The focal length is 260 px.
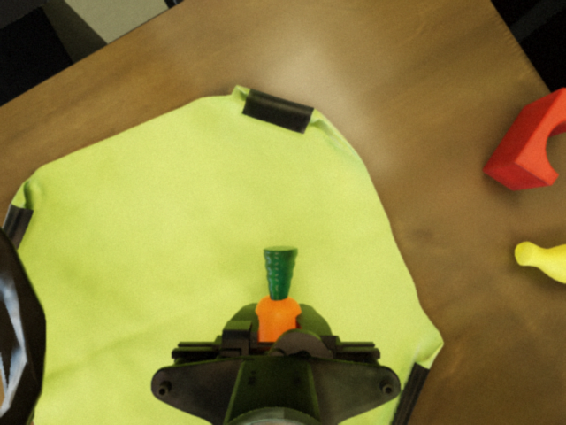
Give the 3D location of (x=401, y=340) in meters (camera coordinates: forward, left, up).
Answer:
(0.191, -0.086, -0.093)

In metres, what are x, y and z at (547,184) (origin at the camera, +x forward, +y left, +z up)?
(0.167, -0.170, 0.018)

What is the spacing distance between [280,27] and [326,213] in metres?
0.15

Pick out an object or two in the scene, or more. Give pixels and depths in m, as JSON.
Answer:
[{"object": "yellow banana", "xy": [551, 261], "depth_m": 0.174}, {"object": "red arch block", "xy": [514, 158], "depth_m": 0.170}]

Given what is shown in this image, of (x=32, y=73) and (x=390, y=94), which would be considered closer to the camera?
(x=390, y=94)

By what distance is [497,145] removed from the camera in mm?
197

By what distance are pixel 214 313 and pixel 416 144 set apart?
0.648 ft

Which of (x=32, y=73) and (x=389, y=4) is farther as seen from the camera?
(x=32, y=73)

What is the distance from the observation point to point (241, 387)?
3.48 inches

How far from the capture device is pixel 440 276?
194 mm

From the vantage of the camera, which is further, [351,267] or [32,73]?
[32,73]

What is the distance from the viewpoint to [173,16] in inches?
8.08

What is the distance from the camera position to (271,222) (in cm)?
19.6

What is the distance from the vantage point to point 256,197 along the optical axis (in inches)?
7.74

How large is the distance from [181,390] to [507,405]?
0.23m

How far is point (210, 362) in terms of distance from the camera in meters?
0.11

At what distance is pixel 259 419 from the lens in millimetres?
64

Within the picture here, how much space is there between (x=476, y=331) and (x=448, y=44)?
0.22 meters
